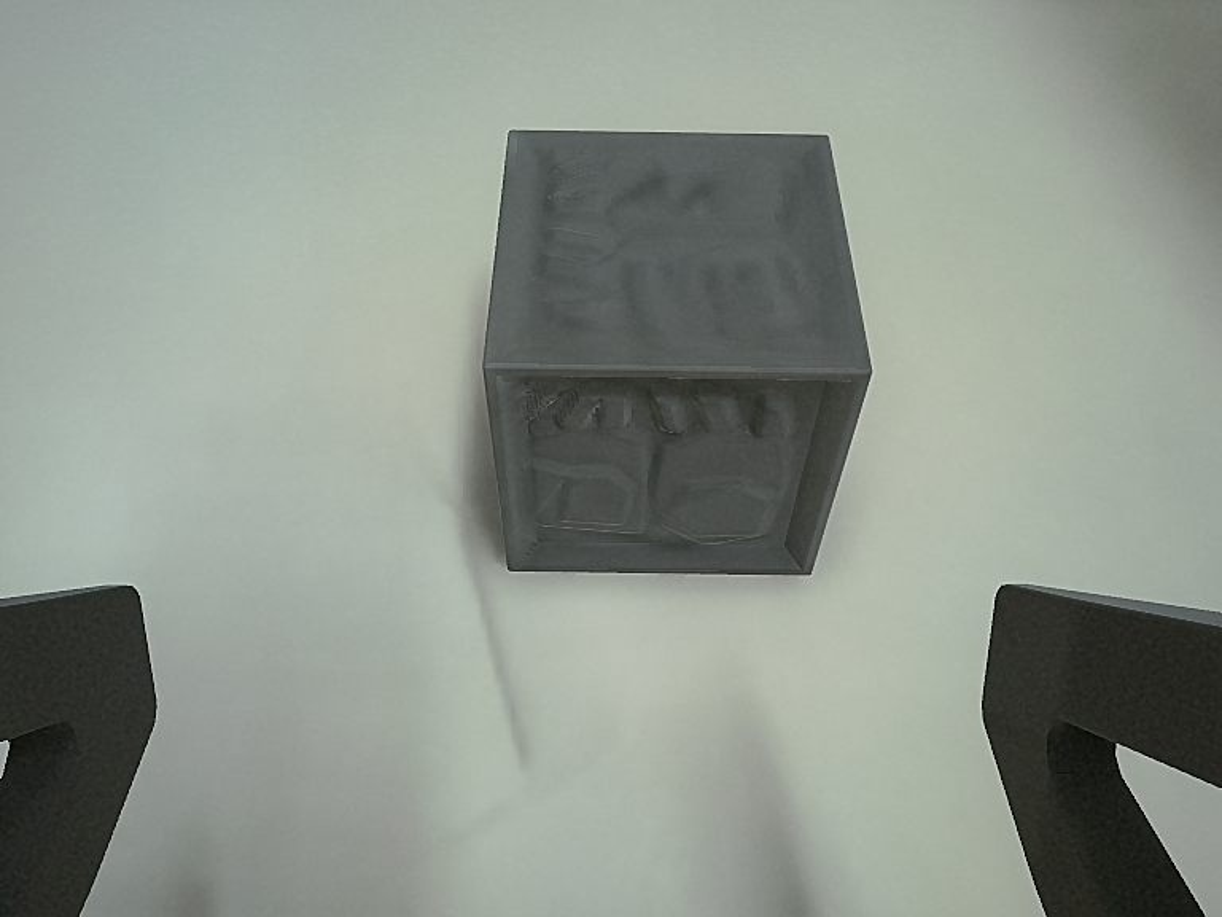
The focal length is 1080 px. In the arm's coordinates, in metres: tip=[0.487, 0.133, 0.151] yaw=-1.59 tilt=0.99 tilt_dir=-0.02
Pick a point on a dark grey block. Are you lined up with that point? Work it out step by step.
Dark grey block: pixel (735, 327)
Going straight down, the gripper lands at: (578, 873)
Error right in the image ≈ 0.021 m
Error up in the image ≈ 0.060 m
Image right, in the arm's axes = (cos(yaw), sin(yaw)) = (cos(-1.59), sin(-1.59)) = (-0.019, -1.000)
Image up, in the arm's axes = (-sin(yaw), cos(yaw)) = (1.000, -0.019)
Move = error right × image right + error up × image up = 0.021 × (-0.019, -1.000) + 0.060 × (1.000, -0.019) = (0.060, -0.022) m
New position = tip + move = (0.487, 0.133) + (0.060, -0.022) = (0.547, 0.111) m
Distance to move = √(0.060² + (-0.022)²) = 0.064 m
Lined up (within 0.02 m)? 0.064 ≥ 0.02, so no
